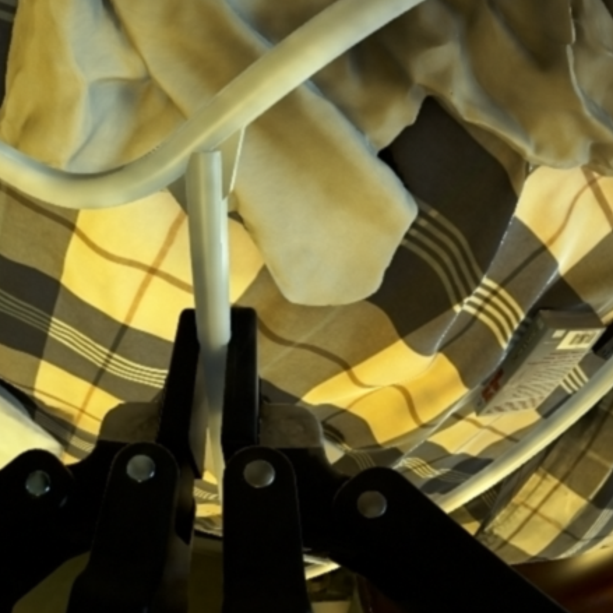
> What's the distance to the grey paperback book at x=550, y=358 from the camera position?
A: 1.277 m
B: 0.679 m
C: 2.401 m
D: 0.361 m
D
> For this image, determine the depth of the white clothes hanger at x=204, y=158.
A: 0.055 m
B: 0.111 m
A
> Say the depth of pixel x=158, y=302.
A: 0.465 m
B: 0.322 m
B
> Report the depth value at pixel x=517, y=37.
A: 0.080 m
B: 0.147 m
B
